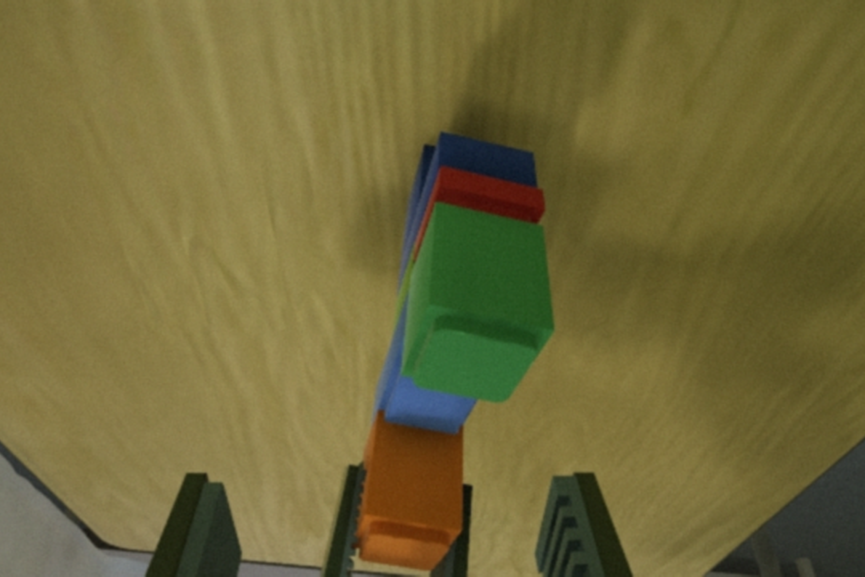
The red brick near (470, 189) lies at roughly 7 in from the camera.
The gap between the jaw tips and the green brick near (482, 338) is about 2 in.
The remaining forward travel before the fingers are even with the surface at (441, 318) is 2 in.
The surface at (776, 151) sits 9 in from the gripper's fingertips.
The side of the gripper that the red brick near (470, 189) is on is the right.
The lateral offset of the surface at (516, 494) from the gripper fingertips is 4 in to the right.
